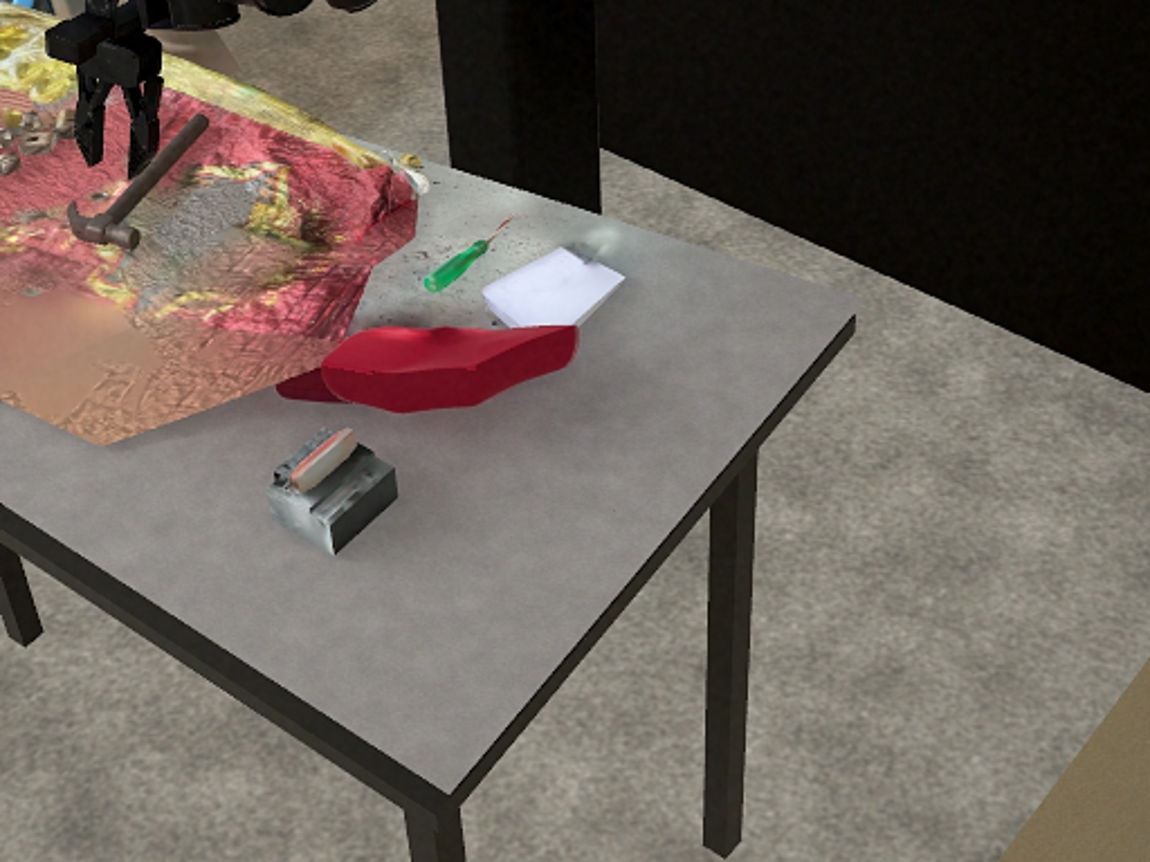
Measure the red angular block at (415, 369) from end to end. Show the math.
Physical span ≈ 27.1 cm
Edges: (314, 369), (560, 369)
Span in the image = 560 − 314 = 246 px
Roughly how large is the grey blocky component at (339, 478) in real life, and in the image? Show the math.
Physical span ≈ 11.7 cm
Edges: (289, 529), (370, 449)
Span in the image = √((370 − 289)² + (529 − 449)²) = 114 px
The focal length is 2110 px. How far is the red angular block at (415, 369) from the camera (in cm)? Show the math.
Depth = focal length × physical span ÷ span in the image = 2110 × 27.1 ÷ 246 = 232.4 cm
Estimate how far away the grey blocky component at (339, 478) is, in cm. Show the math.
Depth = focal length × physical span ÷ span in the image = 2110 × 11.7 ÷ 114 = 216.6 cm
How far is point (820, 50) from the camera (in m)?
3.680
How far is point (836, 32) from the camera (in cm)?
363.2
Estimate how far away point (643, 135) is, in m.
4.106
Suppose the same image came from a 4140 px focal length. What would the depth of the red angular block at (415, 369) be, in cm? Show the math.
Depth = focal length × physical span ÷ span in the image = 4140 × 27.1 ÷ 246 = 456.1 cm
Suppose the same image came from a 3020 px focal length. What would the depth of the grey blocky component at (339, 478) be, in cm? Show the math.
Depth = focal length × physical span ÷ span in the image = 3020 × 11.7 ÷ 114 = 309.9 cm
